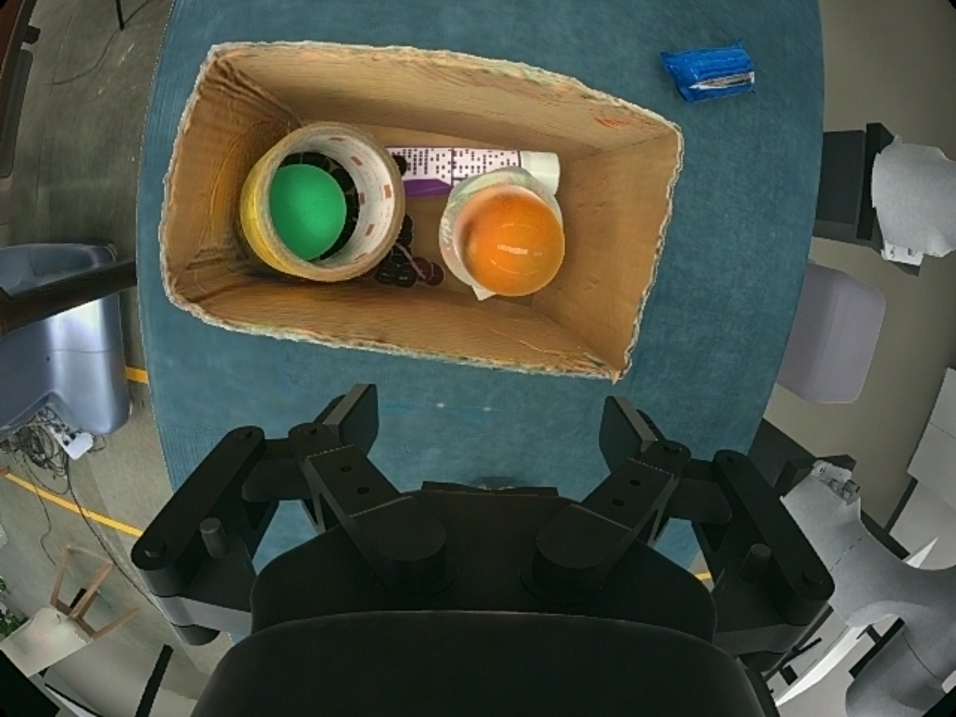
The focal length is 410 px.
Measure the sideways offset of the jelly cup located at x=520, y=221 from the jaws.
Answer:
right 1.6 cm
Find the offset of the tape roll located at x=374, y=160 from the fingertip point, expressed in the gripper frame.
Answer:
left 6.9 cm / up 11.1 cm / forward 9.3 cm
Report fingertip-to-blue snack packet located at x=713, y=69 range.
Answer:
34.3 cm
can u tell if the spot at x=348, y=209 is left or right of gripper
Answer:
left
